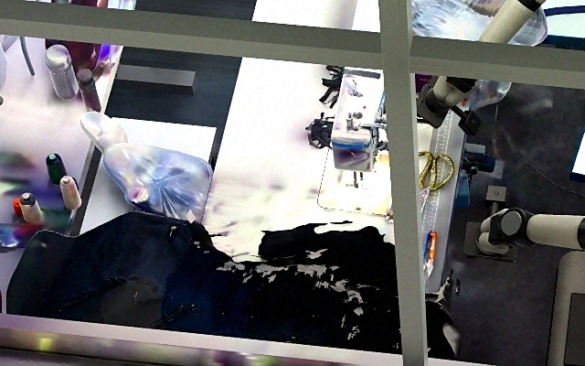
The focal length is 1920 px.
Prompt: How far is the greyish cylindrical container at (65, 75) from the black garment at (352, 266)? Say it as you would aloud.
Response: eighty centimetres

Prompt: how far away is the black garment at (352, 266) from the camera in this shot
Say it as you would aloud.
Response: four hundred six centimetres

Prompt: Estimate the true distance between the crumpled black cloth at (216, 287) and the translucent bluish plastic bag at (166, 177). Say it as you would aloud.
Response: thirty-seven centimetres

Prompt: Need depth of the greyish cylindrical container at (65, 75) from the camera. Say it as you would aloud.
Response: four hundred thirty-one centimetres

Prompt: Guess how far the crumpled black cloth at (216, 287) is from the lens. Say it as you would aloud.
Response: three hundred ninety-five centimetres

